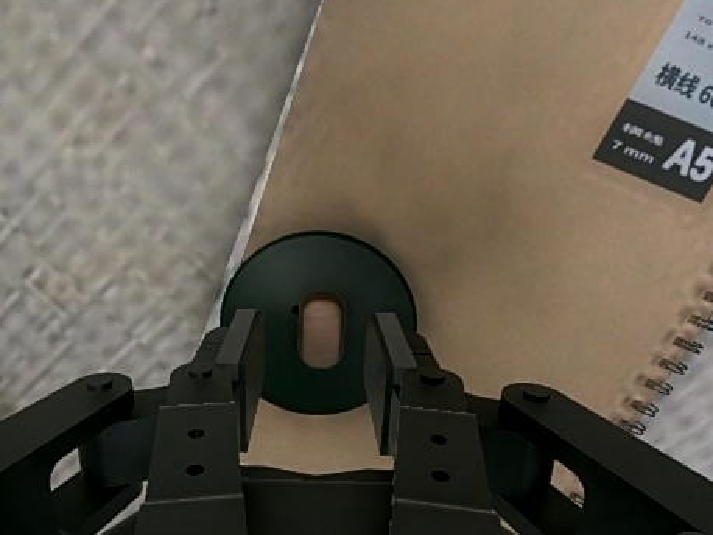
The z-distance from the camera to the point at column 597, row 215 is 18.7 cm.
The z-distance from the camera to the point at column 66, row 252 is 18.8 cm.
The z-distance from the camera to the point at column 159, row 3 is 17.1 cm.
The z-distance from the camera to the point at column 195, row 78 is 17.6 cm.
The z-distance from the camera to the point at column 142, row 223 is 18.7 cm.
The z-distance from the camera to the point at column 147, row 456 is 10.4 cm.
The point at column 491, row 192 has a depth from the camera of 18.3 cm.
